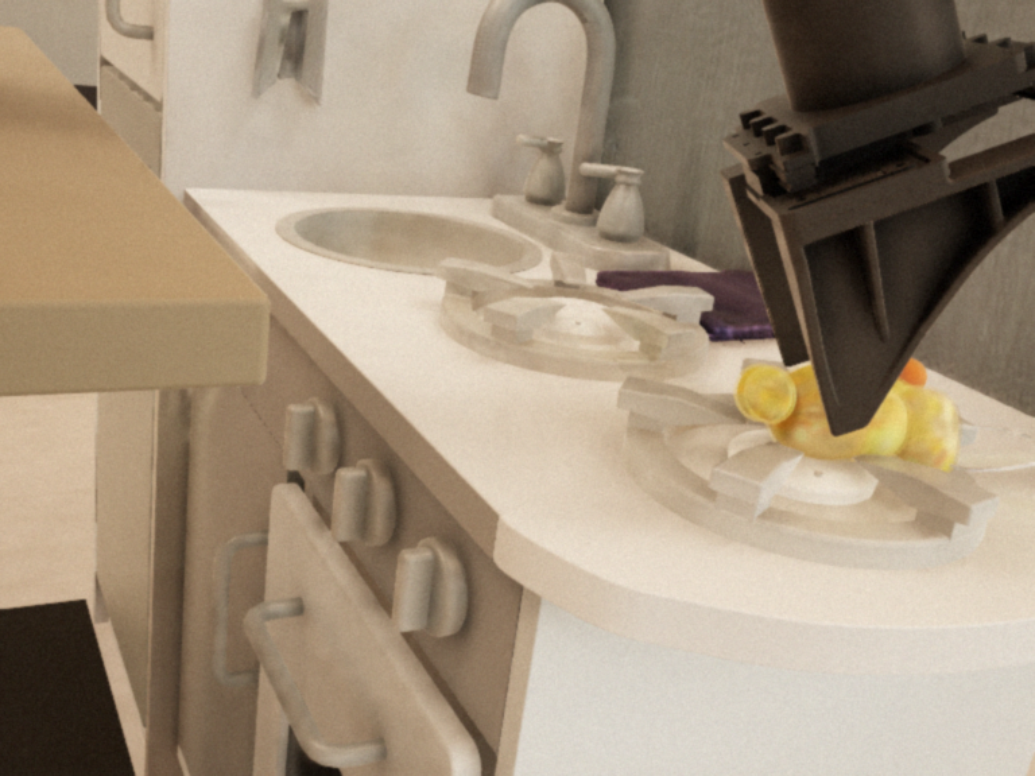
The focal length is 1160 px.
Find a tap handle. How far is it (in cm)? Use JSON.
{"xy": [624, 216], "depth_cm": 70.9}
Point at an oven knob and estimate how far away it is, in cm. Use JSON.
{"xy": [321, 454], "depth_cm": 53.5}
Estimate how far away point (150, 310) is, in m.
0.227
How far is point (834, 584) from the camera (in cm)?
35.7
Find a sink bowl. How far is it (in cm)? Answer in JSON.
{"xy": [380, 228], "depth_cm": 77.3}
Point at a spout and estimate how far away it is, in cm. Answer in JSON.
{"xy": [601, 50], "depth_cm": 71.7}
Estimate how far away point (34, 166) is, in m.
0.324
